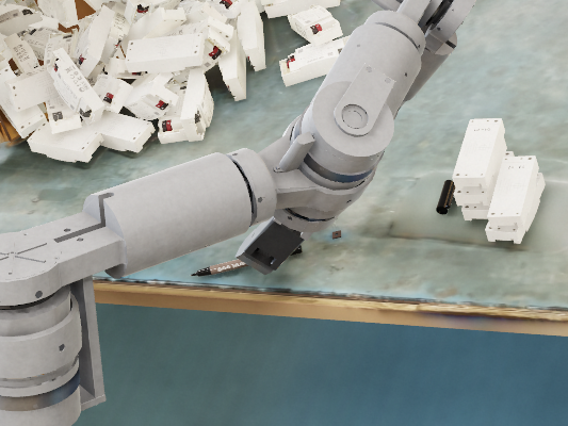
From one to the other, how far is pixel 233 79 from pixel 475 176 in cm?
41.7

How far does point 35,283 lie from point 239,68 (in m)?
0.99

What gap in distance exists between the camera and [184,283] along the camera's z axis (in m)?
2.67

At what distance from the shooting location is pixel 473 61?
2803 millimetres

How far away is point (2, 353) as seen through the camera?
193.1 centimetres

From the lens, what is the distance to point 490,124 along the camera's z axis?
2.60m

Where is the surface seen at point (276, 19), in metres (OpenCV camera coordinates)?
(-0.009, -0.239, 2.969)

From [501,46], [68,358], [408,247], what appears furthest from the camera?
[501,46]

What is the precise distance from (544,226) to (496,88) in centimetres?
24.5

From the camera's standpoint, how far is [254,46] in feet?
9.45

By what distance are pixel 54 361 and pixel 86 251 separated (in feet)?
0.30

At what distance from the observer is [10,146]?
9.635 ft

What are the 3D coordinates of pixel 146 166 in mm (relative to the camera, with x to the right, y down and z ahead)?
(-162, -55, 2834)

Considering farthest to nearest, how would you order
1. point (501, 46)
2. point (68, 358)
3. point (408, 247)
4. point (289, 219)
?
1. point (501, 46)
2. point (408, 247)
3. point (289, 219)
4. point (68, 358)

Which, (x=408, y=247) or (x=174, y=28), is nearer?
(x=408, y=247)

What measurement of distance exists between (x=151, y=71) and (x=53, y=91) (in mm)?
136

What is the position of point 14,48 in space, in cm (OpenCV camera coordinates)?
(-33.8, -20.6, 301.2)

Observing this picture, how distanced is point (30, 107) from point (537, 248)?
69.5cm

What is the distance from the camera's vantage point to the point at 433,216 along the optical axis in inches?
103.56

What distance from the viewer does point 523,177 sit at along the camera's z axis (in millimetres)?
2563

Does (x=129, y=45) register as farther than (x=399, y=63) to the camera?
Yes

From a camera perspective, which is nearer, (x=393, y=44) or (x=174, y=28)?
(x=393, y=44)

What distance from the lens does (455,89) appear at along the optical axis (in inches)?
109.24
